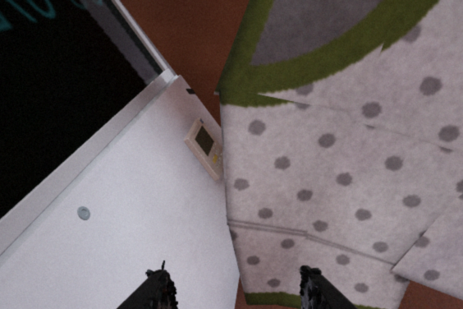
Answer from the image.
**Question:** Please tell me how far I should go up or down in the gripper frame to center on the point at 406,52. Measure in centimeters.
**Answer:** Estimate: 4.8 centimetres up.

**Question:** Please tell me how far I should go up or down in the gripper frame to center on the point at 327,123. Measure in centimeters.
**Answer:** Estimate: 1.4 centimetres up.

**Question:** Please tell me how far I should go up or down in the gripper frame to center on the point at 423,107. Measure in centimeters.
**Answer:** Estimate: 2.5 centimetres up.

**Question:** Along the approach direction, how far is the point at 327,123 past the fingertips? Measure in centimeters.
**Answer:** 9.4 centimetres forward.

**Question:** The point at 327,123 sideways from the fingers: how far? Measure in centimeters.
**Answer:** Best guess: 4.3 centimetres right.

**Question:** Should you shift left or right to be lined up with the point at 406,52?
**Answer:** It's right for the point at 406,52.

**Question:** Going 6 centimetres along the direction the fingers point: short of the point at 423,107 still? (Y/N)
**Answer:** Y

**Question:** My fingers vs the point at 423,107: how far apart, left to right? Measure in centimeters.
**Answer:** Best guess: 8.3 centimetres right.

